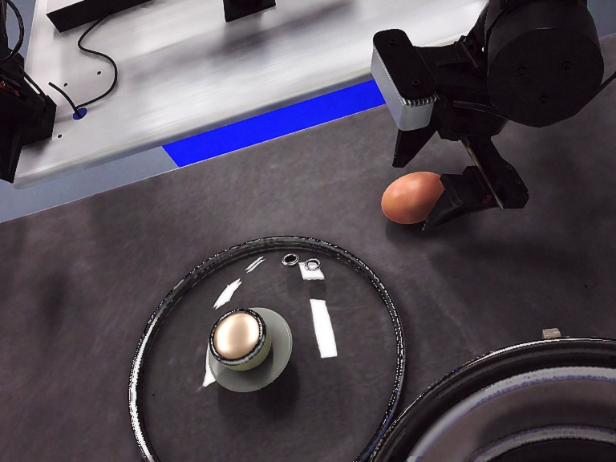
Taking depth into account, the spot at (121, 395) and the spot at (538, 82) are 417 millimeters apart.
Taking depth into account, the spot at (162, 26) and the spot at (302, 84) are 248 millimeters apart.
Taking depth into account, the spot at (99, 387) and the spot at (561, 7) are 467 millimeters apart.
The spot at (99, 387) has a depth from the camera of 560 millimeters.
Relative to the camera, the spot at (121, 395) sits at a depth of 549 millimeters.
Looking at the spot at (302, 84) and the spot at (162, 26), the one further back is the spot at (162, 26).
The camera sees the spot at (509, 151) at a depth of 571 millimeters.
